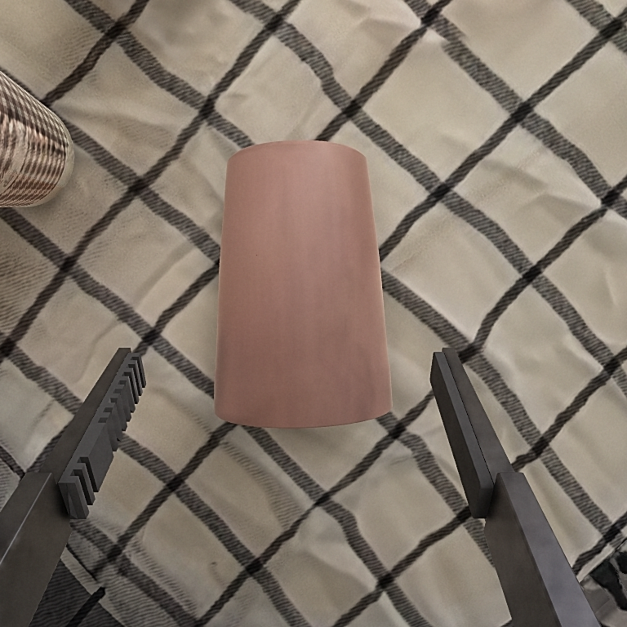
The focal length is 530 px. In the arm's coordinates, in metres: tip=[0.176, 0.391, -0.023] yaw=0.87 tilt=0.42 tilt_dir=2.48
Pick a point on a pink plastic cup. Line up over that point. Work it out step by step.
Pink plastic cup: pixel (311, 296)
Going straight down, the gripper lands at: (291, 353)
Error right in the picture ≈ 0.007 m
Error up in the picture ≈ 0.021 m
Picture right, in the arm's axes = (cos(yaw), sin(yaw)) = (cos(0.87), sin(0.87)) = (0.645, 0.764)
Picture up, in the arm's axes = (-sin(yaw), cos(yaw)) = (-0.764, 0.645)
Move = error right × picture right + error up × picture up = 0.007 × (0.645, 0.764) + 0.021 × (-0.764, 0.645) = (-0.012, 0.019) m
Goal = tip + move = (0.176, 0.391) + (-0.012, 0.019) = (0.164, 0.410) m
Length of the move = √((-0.012)² + 0.019²) = 0.022 m
Already lined up (within 0.02 m)? 0.022 ≥ 0.02, so no
